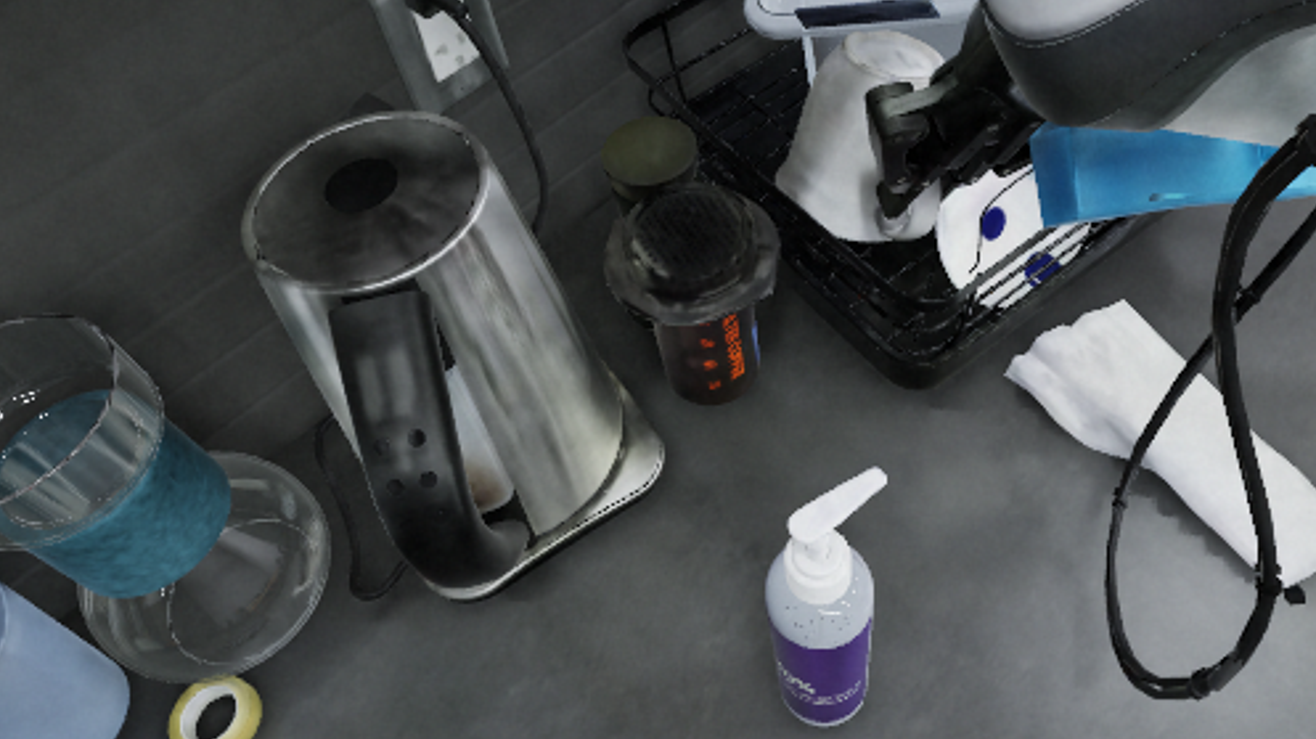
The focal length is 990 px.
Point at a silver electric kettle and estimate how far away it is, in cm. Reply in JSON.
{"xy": [366, 266], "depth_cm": 42.2}
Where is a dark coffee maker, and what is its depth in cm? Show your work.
Pixel: (705, 300)
Endpoints: (651, 322), (780, 241)
Size in pixels = √((780 − 651)² + (322 − 241)²) = 152 px
True size ≈ 8.8 cm
Depth = focal length × true size / size in pixels = 990 × 8.8 / 152 = 57.3 cm
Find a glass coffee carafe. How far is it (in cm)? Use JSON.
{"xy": [226, 531], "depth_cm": 52.2}
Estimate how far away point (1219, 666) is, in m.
0.346
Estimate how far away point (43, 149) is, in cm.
45.4
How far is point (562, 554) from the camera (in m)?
0.599
